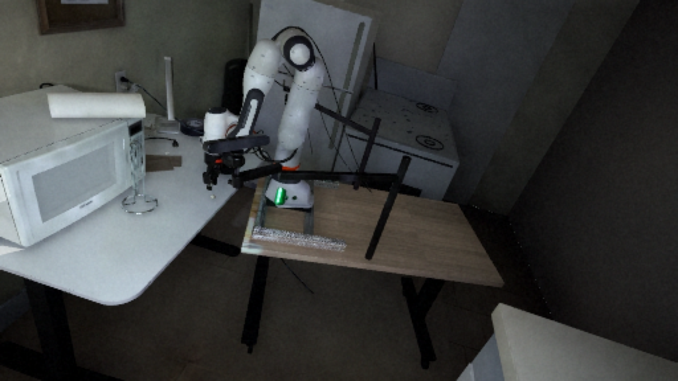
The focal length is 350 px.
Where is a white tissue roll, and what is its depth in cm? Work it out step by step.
Location: (99, 105)
Endpoints: (96, 92), (96, 117)
Size in the image = 117 − 92 = 25 px
True size ≈ 8.9 cm
Depth = focal length × true size ÷ size in the image = 350 × 8.9 ÷ 25 = 124.6 cm
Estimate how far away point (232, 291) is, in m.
2.09
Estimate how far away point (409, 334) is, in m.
2.14
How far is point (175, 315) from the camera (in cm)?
187.3
